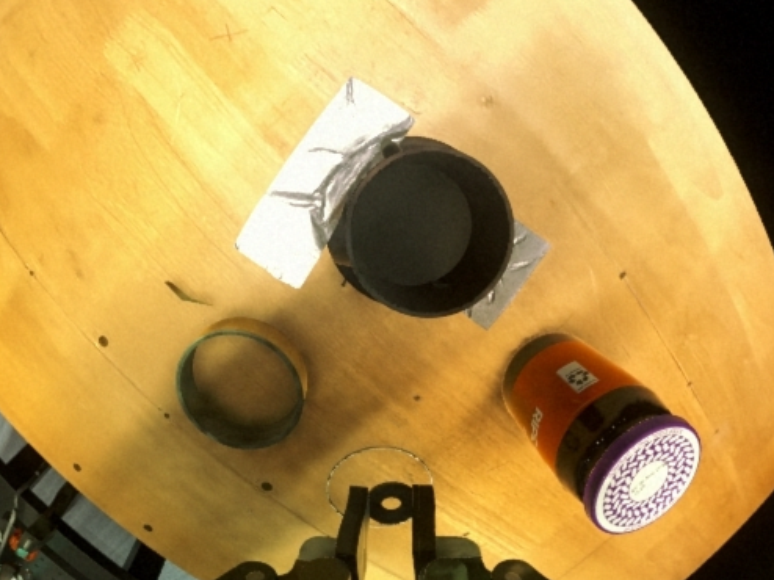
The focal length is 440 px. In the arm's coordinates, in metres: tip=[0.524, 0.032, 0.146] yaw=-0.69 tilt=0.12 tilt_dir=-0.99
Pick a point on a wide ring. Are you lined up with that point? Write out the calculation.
Wide ring: pixel (201, 413)
Where the gripper would land: (371, 359)
Offset right in the image: about -0.115 m
Offset up in the image: about -0.032 m
Image right, in the arm's axes = (cos(yaw), sin(yaw)) = (cos(-0.69), sin(-0.69)) = (0.771, -0.637)
Image up, in the arm's axes = (-sin(yaw), cos(yaw)) = (0.637, 0.771)
Move = offset right * image right + offset up * image up = -0.115 * (0.771, -0.637) + (-0.032) * (0.637, 0.771) = (-0.109, 0.049) m
Goal = tip + move = (0.524, 0.032) + (-0.109, 0.049) = (0.415, 0.081) m
Length of the move = sqrt((-0.109)^2 + 0.049^2) = 0.120 m
Lined up (within 0.02 m)? 0.120 >= 0.02, so no
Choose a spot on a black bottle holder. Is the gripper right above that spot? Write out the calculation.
Black bottle holder: pixel (441, 243)
Where the gripper would land: (371, 359)
Offset right in the image: about 0.042 m
Offset up in the image: about 0.075 m
Image right, in the arm's axes = (cos(yaw), sin(yaw)) = (cos(-0.69), sin(-0.69)) = (0.771, -0.637)
Image up, in the arm's axes = (-sin(yaw), cos(yaw)) = (0.637, 0.771)
Move = offset right * image right + offset up * image up = 0.042 * (0.771, -0.637) + 0.075 * (0.637, 0.771) = (0.080, 0.031) m
Goal = tip + move = (0.524, 0.032) + (0.080, 0.031) = (0.604, 0.063) m
Length of the move = sqrt(0.080^2 + 0.031^2) = 0.086 m
Lined up (within 0.02 m)? 0.086 >= 0.02, so no
